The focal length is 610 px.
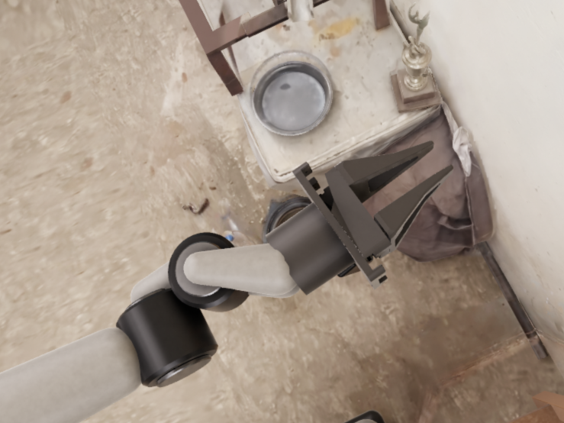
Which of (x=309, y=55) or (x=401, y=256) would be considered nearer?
(x=309, y=55)

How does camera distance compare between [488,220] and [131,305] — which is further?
[488,220]

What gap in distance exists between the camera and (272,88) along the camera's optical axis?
4.113 feet

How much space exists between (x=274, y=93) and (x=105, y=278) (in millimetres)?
835

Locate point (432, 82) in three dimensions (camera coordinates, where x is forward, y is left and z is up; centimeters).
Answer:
(115.1, -28.5, 24.5)

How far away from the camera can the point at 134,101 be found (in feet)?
6.152

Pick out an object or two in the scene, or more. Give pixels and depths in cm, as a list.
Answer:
- round metal container (291, 87): 124.6 cm
- trophy (424, 92): 114.9 cm

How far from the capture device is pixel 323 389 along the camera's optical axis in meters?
1.576

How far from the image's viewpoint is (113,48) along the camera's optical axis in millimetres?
1933

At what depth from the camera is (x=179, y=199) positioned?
1.773 metres

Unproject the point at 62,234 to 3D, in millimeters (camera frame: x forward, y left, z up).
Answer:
(1819, 659, -70)

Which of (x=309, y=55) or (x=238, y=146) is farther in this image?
(x=238, y=146)

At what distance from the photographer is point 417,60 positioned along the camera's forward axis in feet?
3.439

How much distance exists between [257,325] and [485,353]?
0.592m

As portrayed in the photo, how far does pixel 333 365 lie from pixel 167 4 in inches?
48.14

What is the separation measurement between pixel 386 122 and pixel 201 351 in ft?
2.742

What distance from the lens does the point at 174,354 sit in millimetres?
441

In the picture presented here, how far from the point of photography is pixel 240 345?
1.643 metres
